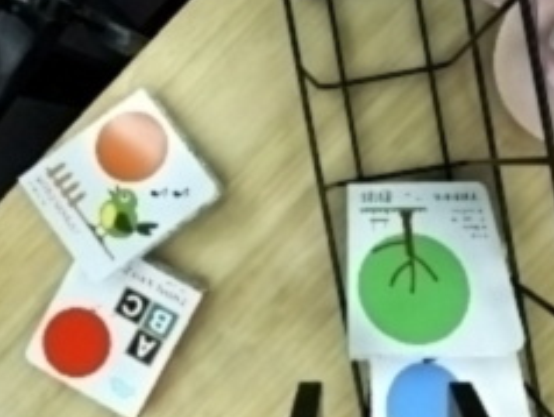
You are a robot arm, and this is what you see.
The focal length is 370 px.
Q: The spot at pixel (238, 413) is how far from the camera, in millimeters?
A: The depth is 292 millimeters.
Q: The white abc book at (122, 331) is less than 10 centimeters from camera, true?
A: no
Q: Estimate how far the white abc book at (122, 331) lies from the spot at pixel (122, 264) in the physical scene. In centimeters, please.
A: I'd say 5.2 centimeters.
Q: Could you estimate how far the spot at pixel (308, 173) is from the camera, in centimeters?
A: The camera is 25.8 centimeters from the spot at pixel (308, 173).
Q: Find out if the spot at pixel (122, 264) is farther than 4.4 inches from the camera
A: yes
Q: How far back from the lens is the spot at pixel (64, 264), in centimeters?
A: I'd estimate 31.5 centimeters.
